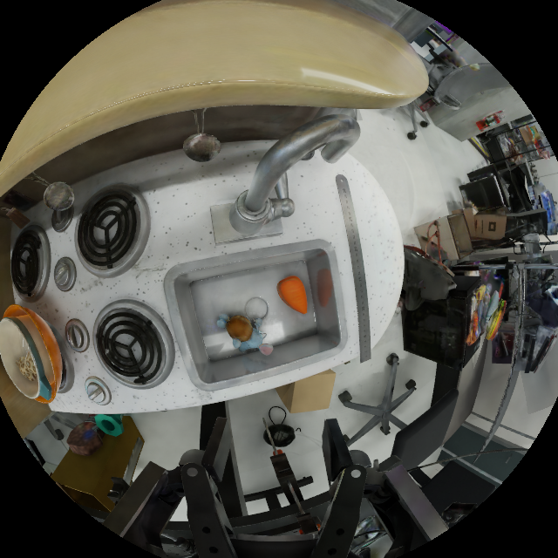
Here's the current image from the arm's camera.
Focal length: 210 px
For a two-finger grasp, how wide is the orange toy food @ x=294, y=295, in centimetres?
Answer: 4.3 cm or so.
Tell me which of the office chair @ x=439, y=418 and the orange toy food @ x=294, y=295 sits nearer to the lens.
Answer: Closer: the orange toy food
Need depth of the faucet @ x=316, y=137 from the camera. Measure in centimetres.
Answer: Around 10.2 cm.
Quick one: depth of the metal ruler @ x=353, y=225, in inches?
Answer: It's 12.6 in away.
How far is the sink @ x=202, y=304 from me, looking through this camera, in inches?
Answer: About 12.7 in from the camera.
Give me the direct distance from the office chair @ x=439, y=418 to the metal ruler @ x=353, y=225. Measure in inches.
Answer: Straight line: 38.8 in.
